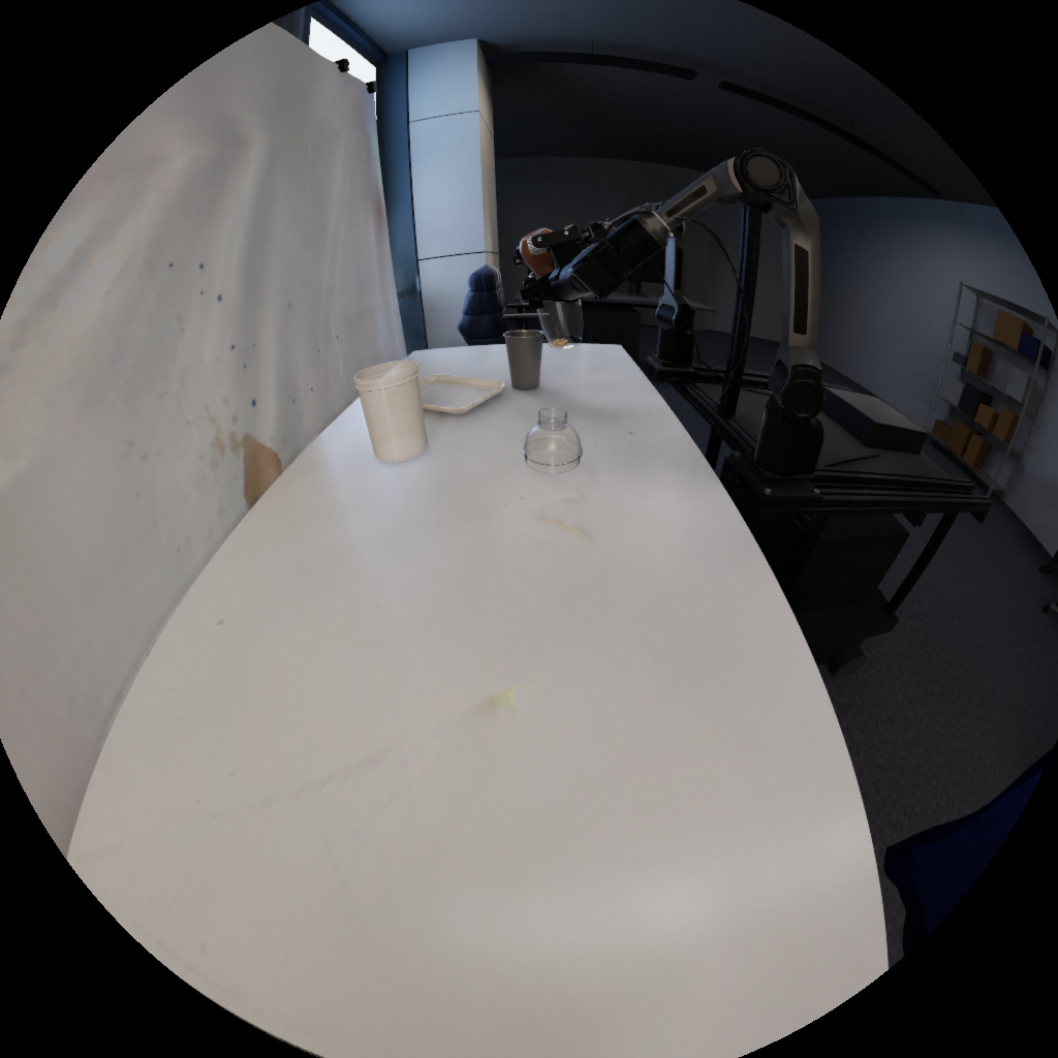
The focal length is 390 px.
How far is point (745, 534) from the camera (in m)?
0.426
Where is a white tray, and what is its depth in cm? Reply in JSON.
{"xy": [454, 396], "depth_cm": 80.3}
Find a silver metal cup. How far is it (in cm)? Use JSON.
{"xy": [522, 361], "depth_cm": 76.8}
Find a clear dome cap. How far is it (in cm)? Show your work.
Location: (557, 456)
Endpoints: (524, 440), (580, 440)
Span in pixels = 580 - 524 = 56 px
Real span ~ 7.8 cm
Distance from the camera = focal length * real span / span in pixels = 390 * 7.8 / 56 = 54.3 cm
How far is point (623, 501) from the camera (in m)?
0.484
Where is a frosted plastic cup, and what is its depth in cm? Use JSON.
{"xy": [382, 403], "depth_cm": 51.5}
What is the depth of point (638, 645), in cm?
31.9
